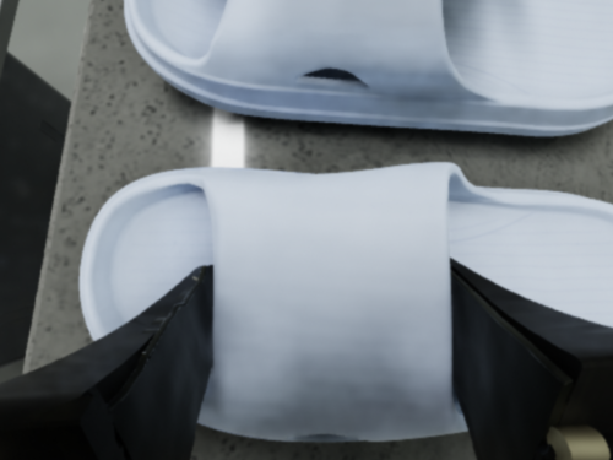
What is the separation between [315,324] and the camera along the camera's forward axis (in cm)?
9.5

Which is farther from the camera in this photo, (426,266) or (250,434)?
(250,434)

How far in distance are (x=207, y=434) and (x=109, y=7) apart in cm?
19.9

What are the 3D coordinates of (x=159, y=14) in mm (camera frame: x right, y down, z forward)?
(-57, -85, 130)

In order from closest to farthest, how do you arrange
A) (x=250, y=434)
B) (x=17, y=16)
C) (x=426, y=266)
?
(x=426, y=266) < (x=250, y=434) < (x=17, y=16)

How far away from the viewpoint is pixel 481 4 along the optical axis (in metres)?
0.15

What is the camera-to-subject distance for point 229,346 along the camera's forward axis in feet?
0.34

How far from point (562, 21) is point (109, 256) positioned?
21.2 cm

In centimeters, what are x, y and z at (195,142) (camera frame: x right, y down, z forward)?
(-5.1, -4.1, 15.7)

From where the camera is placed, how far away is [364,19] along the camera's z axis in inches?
4.14

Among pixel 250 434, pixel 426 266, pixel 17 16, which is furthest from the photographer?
pixel 17 16

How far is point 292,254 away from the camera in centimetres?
9.8

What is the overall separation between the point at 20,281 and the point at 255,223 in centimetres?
55.0

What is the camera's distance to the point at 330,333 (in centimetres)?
9.4

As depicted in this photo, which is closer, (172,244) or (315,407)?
(315,407)

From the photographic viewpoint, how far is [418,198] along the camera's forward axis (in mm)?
96

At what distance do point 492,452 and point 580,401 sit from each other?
0.104 ft

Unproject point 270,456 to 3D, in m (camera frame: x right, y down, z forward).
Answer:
(-0.014, 0.092, 0.146)

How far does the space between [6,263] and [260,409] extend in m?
0.52

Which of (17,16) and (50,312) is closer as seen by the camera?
(50,312)

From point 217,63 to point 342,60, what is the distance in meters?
0.05

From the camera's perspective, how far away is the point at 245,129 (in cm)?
15.9

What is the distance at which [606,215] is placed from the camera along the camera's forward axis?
13.6 centimetres
